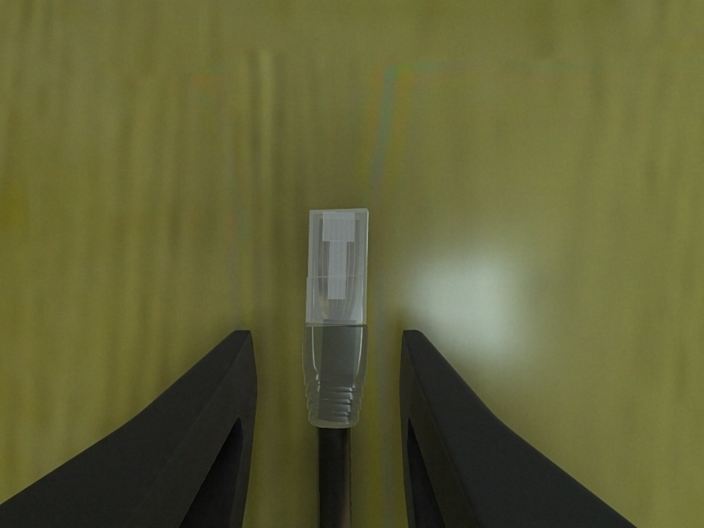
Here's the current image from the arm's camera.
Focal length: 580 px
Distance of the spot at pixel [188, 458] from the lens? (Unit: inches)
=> 2.5 in or so.
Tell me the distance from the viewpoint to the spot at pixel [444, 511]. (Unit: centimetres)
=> Its depth is about 6.2 cm.
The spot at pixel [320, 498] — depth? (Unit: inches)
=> That's 4.4 in.
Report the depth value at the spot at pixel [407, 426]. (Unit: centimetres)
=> Around 9.1 cm.
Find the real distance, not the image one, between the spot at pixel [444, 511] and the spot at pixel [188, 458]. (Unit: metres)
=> About 0.029 m.
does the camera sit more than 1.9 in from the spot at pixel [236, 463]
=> yes
